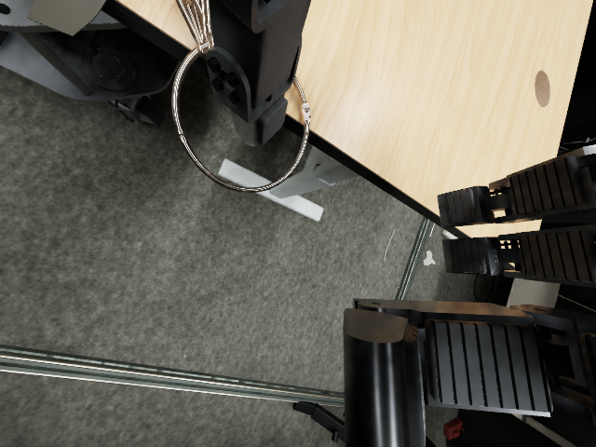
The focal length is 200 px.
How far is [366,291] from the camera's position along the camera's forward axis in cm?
101.9

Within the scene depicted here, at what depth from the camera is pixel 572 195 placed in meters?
0.081

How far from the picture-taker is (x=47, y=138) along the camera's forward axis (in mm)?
555

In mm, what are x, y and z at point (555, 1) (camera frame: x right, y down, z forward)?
(371, -320, 286)

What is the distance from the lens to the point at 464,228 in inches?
8.62

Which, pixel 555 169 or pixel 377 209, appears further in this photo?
pixel 377 209

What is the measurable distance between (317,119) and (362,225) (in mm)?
910

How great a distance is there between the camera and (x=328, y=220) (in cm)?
91.7

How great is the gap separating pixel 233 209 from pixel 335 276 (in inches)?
21.81

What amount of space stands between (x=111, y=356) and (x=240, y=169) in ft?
2.387

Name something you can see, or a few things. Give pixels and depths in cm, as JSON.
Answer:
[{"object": "shiny metal ring", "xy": [206, 42], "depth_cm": 10.9}]

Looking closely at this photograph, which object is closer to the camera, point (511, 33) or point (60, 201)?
point (511, 33)

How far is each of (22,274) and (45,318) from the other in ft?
0.446

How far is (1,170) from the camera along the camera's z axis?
524 mm

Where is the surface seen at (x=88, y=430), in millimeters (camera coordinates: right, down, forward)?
(-643, 637, 611)

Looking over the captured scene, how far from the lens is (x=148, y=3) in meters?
0.104

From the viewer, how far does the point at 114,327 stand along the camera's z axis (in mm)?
626

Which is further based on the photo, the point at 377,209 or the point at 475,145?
the point at 377,209
